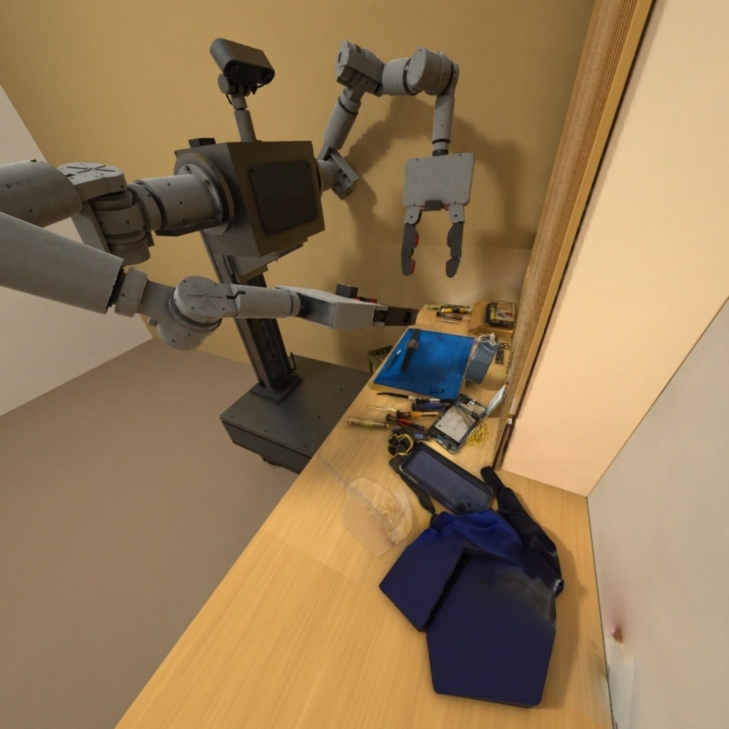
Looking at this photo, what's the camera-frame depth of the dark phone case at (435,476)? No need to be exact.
55 centimeters
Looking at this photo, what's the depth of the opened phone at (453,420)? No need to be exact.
65 centimeters
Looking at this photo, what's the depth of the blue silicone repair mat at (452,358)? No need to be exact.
85 centimeters
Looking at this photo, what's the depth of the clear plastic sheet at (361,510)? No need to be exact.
51 centimeters
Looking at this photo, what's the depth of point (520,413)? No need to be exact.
46 centimeters
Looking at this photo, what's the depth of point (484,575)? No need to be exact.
39 centimeters
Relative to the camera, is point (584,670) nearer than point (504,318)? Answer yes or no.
yes
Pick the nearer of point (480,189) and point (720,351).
point (720,351)
